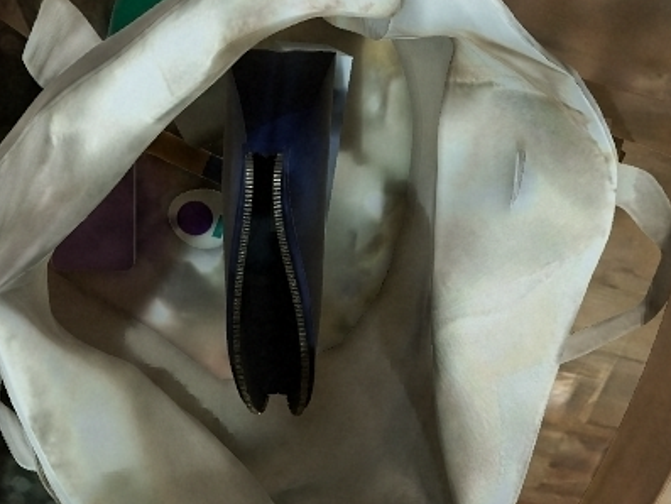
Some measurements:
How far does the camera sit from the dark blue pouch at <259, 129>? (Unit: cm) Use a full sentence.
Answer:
The estimated depth of the dark blue pouch at <259, 129> from the camera is 30.8 cm.
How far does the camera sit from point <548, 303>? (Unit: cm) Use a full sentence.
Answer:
The estimated depth of point <548, 303> from the camera is 31.4 cm.
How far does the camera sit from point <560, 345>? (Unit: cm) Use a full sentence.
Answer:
The estimated depth of point <560, 345> from the camera is 31.2 cm.
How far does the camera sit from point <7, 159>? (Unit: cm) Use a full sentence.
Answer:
The estimated depth of point <7, 159> from the camera is 23.7 cm.
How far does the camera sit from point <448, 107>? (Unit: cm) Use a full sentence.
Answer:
The estimated depth of point <448, 107> from the camera is 30.4 cm.
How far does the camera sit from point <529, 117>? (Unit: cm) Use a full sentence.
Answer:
The estimated depth of point <529, 117> from the camera is 29.4 cm.
